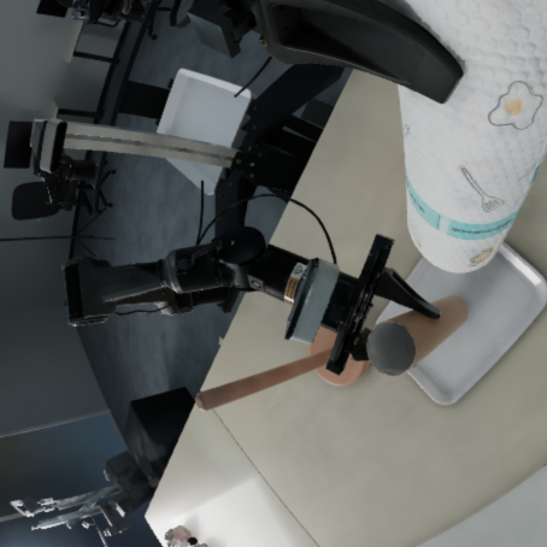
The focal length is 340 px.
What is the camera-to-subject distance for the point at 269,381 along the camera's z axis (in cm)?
47.1

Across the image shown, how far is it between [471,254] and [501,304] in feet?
0.97

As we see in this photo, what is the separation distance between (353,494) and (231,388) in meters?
0.43

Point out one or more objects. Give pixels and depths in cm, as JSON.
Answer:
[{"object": "empty brown cardboard tube", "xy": [386, 354], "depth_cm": 32.2}]

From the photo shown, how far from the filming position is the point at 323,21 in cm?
10.8

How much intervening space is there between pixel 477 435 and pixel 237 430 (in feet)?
2.05

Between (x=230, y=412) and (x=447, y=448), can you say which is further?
(x=230, y=412)

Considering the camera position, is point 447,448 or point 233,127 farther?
point 233,127

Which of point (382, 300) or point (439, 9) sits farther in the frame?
point (382, 300)

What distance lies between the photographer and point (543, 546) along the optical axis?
0.20 m

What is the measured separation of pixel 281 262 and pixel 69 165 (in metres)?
1.03

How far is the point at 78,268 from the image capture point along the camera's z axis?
421 millimetres

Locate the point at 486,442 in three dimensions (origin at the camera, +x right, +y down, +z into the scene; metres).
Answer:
(0.349, 0.263, 0.429)

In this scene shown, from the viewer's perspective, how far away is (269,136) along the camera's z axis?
76.5 cm

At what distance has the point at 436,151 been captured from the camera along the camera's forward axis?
140 mm

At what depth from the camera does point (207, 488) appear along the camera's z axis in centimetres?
99.9

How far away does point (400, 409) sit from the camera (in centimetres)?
54.2

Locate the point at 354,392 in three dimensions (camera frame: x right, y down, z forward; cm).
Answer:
(15.7, 22.3, 60.9)
